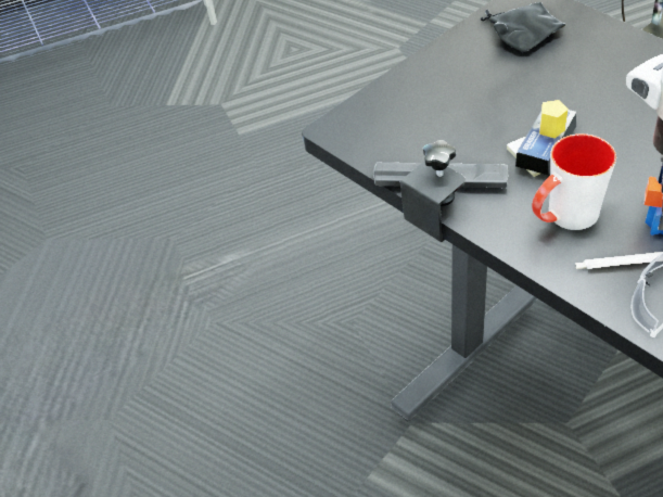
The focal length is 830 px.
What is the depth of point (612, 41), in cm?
146.9
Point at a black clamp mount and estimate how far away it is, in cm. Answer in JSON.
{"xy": [421, 183], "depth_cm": 121.1}
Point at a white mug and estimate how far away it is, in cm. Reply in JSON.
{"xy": [591, 158], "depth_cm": 118.5}
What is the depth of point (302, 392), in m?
2.080
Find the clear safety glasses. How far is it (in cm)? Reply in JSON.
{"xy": [648, 321], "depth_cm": 108.2}
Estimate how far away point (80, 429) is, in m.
2.034
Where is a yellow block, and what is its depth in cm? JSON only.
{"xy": [550, 119], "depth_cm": 124.6}
